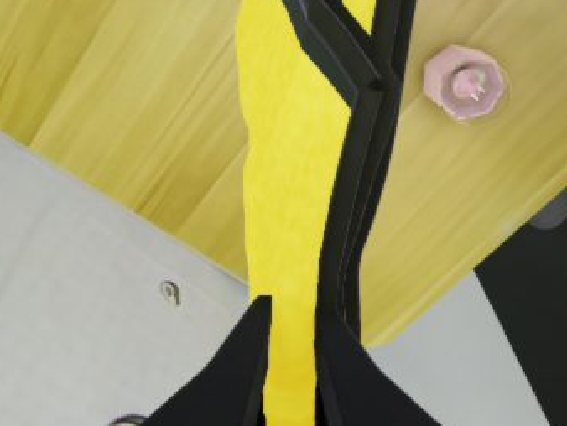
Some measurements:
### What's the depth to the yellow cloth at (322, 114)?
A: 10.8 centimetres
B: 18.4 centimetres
A: 10.8 centimetres

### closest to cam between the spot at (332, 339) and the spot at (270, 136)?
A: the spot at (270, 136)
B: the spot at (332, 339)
B: the spot at (332, 339)

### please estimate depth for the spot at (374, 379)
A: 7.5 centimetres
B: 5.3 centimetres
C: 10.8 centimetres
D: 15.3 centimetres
A: 7.5 centimetres

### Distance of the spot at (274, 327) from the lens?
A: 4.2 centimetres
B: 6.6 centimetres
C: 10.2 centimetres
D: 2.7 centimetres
C: 10.2 centimetres

